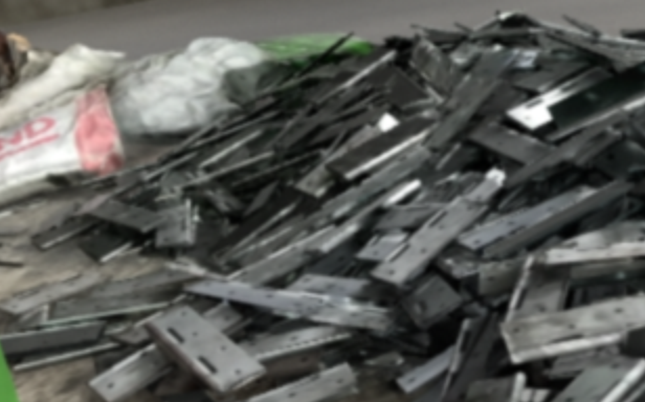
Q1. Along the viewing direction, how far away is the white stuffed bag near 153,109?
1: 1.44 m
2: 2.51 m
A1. 1

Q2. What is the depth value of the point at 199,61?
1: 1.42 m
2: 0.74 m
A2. 1

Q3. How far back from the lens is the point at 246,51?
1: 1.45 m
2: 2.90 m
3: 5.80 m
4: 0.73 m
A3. 1

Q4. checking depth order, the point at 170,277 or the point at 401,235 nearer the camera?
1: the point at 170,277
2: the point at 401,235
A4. 2

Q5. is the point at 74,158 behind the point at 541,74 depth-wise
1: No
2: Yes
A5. 2

